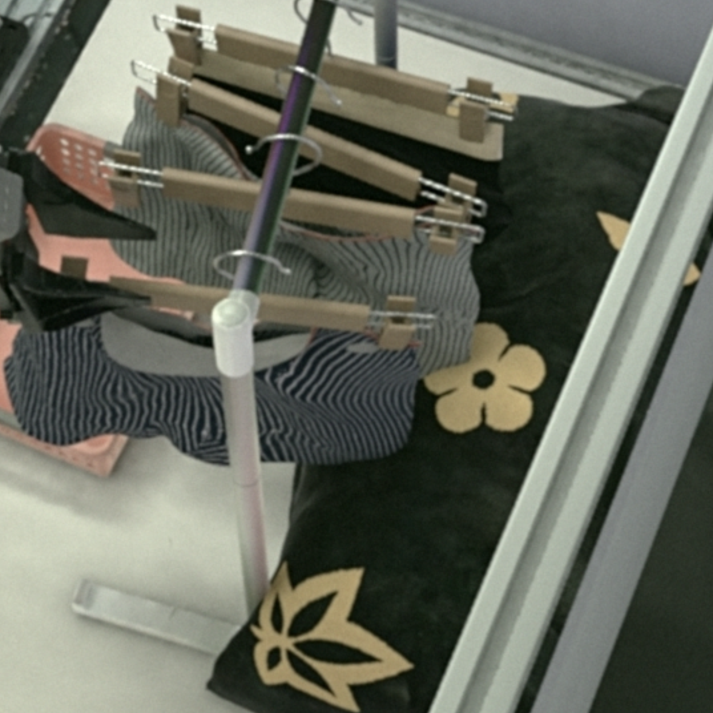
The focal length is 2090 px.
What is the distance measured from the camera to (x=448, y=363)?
1.75 metres

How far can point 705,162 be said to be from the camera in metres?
0.96

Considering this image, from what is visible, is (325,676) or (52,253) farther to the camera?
(52,253)

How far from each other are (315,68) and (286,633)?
487 mm

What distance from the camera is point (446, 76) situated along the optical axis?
2121 millimetres

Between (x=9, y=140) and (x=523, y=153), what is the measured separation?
56.5 cm

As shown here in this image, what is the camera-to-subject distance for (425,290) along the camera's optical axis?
1640 millimetres

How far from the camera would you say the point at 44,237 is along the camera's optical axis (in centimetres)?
204.4

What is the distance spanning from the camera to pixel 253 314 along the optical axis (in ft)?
4.58

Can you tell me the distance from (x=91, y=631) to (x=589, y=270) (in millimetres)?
549

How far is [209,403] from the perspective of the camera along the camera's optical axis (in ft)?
5.54

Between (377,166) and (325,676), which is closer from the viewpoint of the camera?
(377,166)

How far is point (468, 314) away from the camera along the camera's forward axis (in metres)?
1.69

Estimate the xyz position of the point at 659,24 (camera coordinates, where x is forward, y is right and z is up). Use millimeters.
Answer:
(2080, 297, 326)

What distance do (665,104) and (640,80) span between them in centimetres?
20.4

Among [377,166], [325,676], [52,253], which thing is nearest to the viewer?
[377,166]

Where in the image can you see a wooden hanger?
[272,311]

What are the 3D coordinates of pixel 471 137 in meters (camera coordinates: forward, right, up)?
(1.587, 0.087, 0.165)
